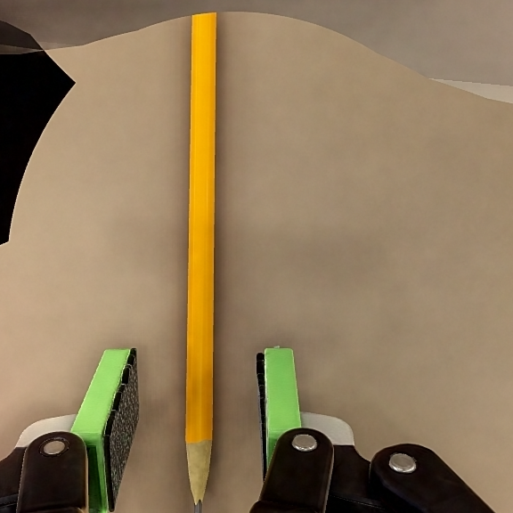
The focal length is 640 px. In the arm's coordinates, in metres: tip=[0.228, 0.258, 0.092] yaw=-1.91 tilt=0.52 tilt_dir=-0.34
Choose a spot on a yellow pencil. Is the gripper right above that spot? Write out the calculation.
Yellow pencil: at (199, 89)
Spot straight below the gripper: (199, 379)
Gap right in the picture: about 0.000 m
Gap up in the picture: about 0.085 m
Picture right, in the arm's axes = (cos(yaw), sin(yaw)) = (cos(-1.91), sin(-1.91)) = (-0.333, -0.943)
Picture up, in the arm's axes = (-sin(yaw), cos(yaw)) = (0.943, -0.333)
Move = gap right * picture right + gap up * picture up = 0.000 * (-0.333, -0.943) + 0.085 * (0.943, -0.333) = (0.080, -0.028) m
Target = tip + move = (0.228, 0.258) + (0.080, -0.028) = (0.308, 0.230) m
Distance to move = sqrt(0.080^2 + (-0.028)^2) = 0.085 m
Lined up (within 0.02 m)? 0.085 >= 0.02, so no
